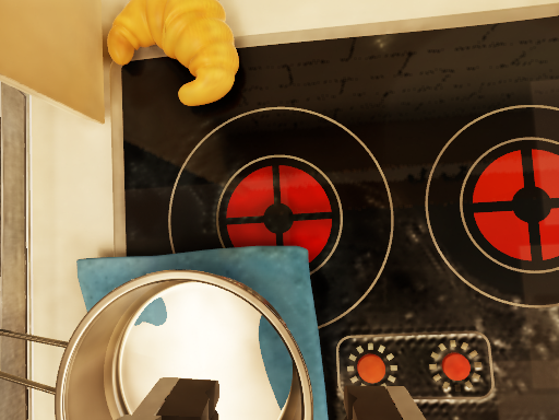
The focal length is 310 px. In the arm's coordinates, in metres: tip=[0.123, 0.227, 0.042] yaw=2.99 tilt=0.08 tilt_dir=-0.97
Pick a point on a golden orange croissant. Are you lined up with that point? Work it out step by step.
Golden orange croissant: at (188, 32)
Going straight down, the gripper lands at: (290, 341)
Error right in the image ≈ -0.046 m
Error up in the image ≈ 0.131 m
Image right, in the arm's axes = (cos(yaw), sin(yaw)) = (cos(2.99), sin(2.99)) = (-0.989, 0.151)
Image up, in the arm's axes = (-sin(yaw), cos(yaw)) = (-0.151, -0.989)
Move = error right · image right + error up · image up = -0.046 · (-0.989, 0.151) + 0.131 · (-0.151, -0.989) = (0.026, -0.137) m
Target = tip + move = (0.123, 0.227) + (0.026, -0.137) = (0.149, 0.090) m
Distance to move = √(0.026² + (-0.137)²) = 0.139 m
Lined up (within 0.02 m)? 0.139 ≥ 0.02, so no
